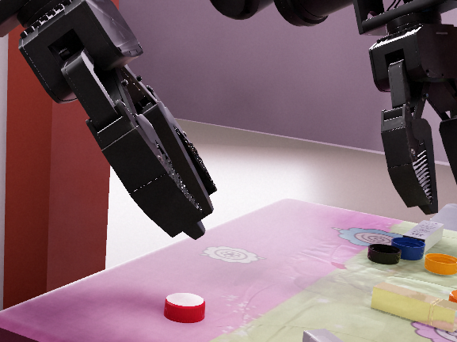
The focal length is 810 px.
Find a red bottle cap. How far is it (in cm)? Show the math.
Position in the image: (187, 312)
Opposite edges: (164, 307), (205, 307)
Size in the image = 205 − 164 = 41 px
Real size ≈ 3.0 cm
Distance from the camera = focal length × real size ÷ size in the image = 810 × 3.0 ÷ 41 = 59.3 cm
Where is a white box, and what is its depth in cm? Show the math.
Position in the image: (428, 236)
Opposite edges: (417, 224), (434, 244)
Size in the image = √((434 − 417)² + (244 − 224)²) = 26 px
Real size ≈ 2.8 cm
Distance from the camera = focal length × real size ÷ size in the image = 810 × 2.8 ÷ 26 = 87.2 cm
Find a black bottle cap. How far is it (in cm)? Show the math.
Position in the image: (376, 256)
Opposite edges: (367, 251), (400, 257)
Size in the image = √((400 − 367)² + (257 − 251)²) = 34 px
Real size ≈ 3.0 cm
Distance from the camera = focal length × real size ÷ size in the image = 810 × 3.0 ÷ 34 = 71.5 cm
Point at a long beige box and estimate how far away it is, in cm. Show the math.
Position in the image: (452, 318)
Opposite edges: (442, 329), (450, 300)
Size in the image = √((450 − 442)² + (329 − 300)²) = 30 px
Real size ≈ 2.3 cm
Distance from the camera = focal length × real size ÷ size in the image = 810 × 2.3 ÷ 30 = 62.1 cm
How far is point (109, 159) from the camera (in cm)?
48.1
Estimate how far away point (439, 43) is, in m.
0.73
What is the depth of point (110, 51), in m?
0.49
